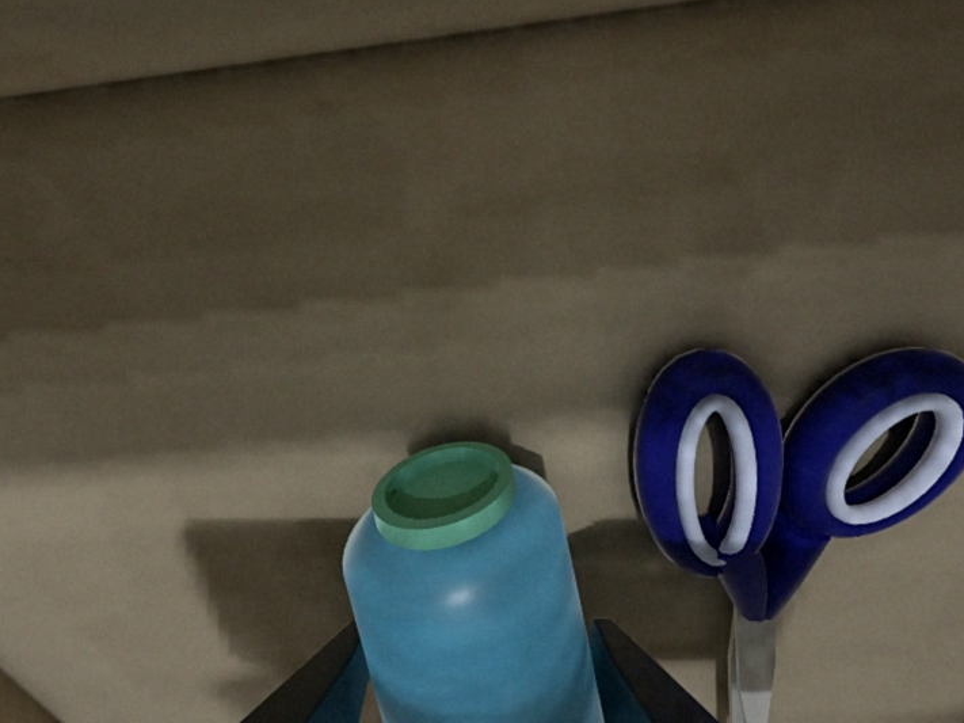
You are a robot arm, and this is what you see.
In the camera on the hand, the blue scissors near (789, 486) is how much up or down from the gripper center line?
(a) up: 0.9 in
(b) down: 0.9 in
a
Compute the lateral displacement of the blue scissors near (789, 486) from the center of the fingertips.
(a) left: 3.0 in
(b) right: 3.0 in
b
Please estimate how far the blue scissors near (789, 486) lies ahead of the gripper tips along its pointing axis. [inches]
0.8 in
